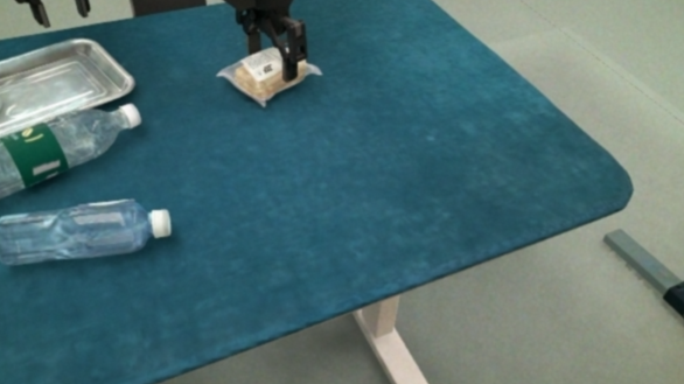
From the viewpoint of this photo, the spot at pixel (368, 336) is 147.6 cm away.
Measured from the camera, the clear bottle @ (8, 161) is 73.3 cm away.
The depth at the spot at pixel (413, 382) is 138.8 cm.
The picture puts the bread bag @ (245, 74) at a depth of 91.3 cm.
In this photo, of the spot at pixel (44, 134) and the spot at pixel (404, 357), the one closer to the camera is the spot at pixel (44, 134).
The clear bottle @ (8, 161) and the spot at pixel (381, 335) sit about 95.9 cm from each other.
The bread bag @ (245, 74) lies at a distance from the spot at pixel (404, 357) of about 82.2 cm.
The segment joining the spot at pixel (273, 35) and the spot at pixel (42, 109) has a length of 35.4 cm.
